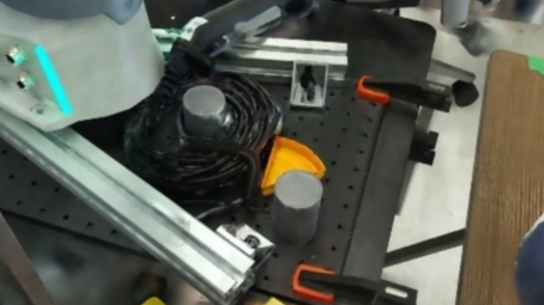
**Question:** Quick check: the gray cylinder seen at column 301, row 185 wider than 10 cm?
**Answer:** No

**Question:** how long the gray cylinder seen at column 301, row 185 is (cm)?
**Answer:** 7.5

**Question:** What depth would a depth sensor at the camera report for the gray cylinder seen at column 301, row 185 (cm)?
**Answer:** 49.3

